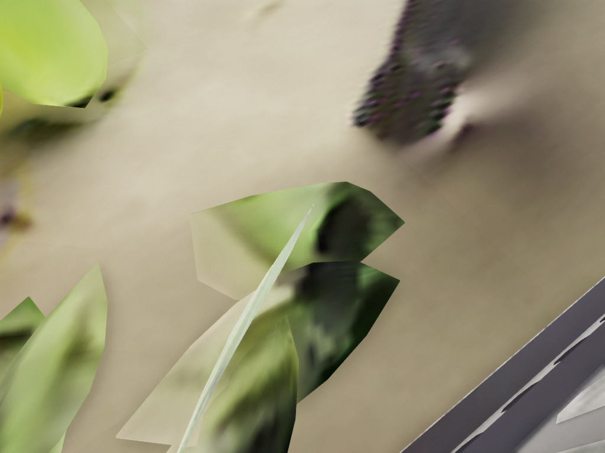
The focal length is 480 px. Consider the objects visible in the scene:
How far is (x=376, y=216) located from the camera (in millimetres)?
174

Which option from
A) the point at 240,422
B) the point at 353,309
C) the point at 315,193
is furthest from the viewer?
the point at 315,193

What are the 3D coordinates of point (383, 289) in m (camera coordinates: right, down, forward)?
(0.028, 0.022, 0.168)

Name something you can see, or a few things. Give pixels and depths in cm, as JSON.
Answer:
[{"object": "leaf", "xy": [51, 384], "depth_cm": 15.4}]

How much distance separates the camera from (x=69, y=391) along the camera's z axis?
0.500 ft

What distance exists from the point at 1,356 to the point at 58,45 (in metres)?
0.132

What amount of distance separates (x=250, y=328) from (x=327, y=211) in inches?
2.04

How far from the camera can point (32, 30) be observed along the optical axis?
0.682ft

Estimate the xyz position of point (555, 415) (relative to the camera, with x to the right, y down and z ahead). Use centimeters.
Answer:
(4.2, 3.1, 8.0)

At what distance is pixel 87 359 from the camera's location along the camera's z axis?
0.157 meters

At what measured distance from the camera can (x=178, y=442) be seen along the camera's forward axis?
14.7cm

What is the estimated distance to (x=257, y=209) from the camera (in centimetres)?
18.9

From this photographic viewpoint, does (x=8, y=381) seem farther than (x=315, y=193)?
No

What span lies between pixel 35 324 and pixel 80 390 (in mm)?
30

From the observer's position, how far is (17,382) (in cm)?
15.4

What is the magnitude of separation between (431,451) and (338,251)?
7.0cm

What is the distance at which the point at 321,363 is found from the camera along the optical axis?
160 mm
